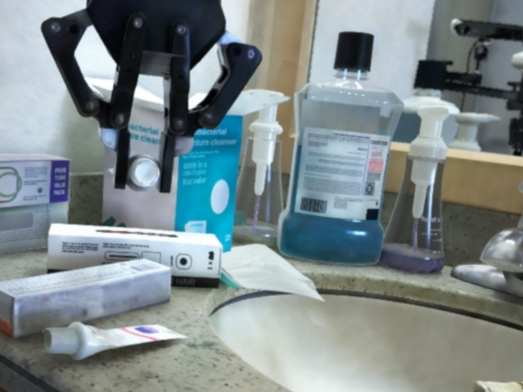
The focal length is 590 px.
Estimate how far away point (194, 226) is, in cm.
62.3
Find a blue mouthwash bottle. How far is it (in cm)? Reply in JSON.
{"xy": [335, 137], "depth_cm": 66.9}
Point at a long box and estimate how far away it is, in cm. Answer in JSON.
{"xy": [129, 280], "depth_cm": 45.7}
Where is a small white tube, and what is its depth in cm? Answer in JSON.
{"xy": [73, 336], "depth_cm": 36.1}
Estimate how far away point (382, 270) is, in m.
0.687
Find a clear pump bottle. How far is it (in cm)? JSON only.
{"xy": [418, 213], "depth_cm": 68.3}
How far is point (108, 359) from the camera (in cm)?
37.6
